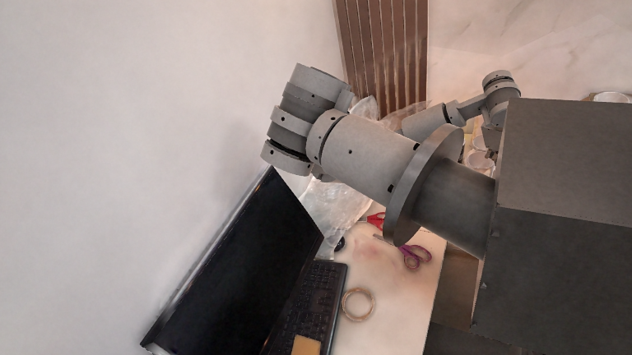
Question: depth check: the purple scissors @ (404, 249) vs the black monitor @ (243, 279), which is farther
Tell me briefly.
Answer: Farther: the purple scissors

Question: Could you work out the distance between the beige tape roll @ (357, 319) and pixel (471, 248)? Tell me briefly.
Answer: About 610 mm.

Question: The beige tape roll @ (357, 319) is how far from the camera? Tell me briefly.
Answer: 941 mm or so.

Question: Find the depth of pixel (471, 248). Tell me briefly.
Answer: I'd say 406 mm.

